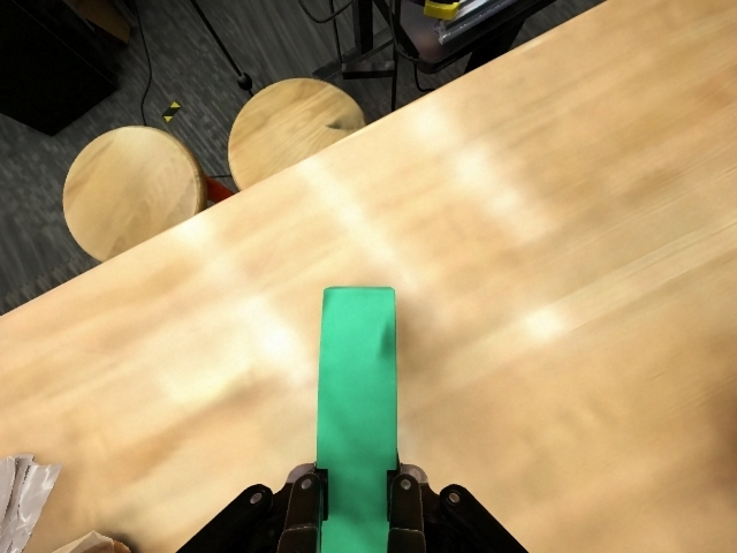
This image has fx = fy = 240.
[request] Say the depth of the surface at x=91, y=235. Give it in metres.
[reply] 0.538 m
[request] For this image, is the surface at x=572, y=515 less than 0.09 m away from the camera? Yes or no?
[reply] No
[request] What's the range from the camera to the surface at x=225, y=40? Give it in metres.
[reply] 1.265 m
[request] Work out how far the surface at x=337, y=110 is from the camera's viewpoint. Give it in metres.
[reply] 0.533 m
[request] What depth would a depth sensor at the camera report for the surface at x=470, y=401? Give it in metres.
[reply] 0.193 m
[request] Identify the one closer to the camera: the surface at x=111, y=512 or the surface at x=381, y=366.
[reply] The surface at x=381, y=366
